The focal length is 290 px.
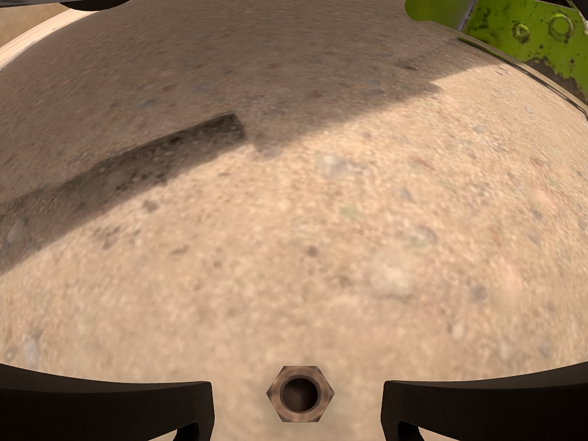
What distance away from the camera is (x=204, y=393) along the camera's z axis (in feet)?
0.208

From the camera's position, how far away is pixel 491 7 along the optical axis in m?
0.313

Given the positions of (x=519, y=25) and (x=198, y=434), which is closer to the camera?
(x=198, y=434)

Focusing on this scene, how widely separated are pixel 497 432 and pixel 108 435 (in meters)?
0.053

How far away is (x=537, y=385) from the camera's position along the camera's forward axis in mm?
21

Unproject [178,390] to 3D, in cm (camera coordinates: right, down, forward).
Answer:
(-2.4, 3.5, 4.9)

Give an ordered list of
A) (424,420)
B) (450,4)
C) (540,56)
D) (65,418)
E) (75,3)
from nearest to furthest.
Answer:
(65,418) → (424,420) → (540,56) → (450,4) → (75,3)

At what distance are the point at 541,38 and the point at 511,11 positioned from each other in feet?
0.224

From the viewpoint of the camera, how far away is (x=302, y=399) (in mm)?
84

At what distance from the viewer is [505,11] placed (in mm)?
299

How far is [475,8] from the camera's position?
338mm

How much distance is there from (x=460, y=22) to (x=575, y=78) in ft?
0.768

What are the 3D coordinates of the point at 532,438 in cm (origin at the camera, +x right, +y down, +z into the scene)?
(2.8, 2.6, 1.8)

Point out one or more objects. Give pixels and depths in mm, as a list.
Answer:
- lug nut [297, 386]: 87 mm

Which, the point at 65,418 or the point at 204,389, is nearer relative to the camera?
the point at 65,418

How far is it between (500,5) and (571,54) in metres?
0.147

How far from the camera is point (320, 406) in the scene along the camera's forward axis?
0.244ft

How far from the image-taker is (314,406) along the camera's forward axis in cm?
7.3
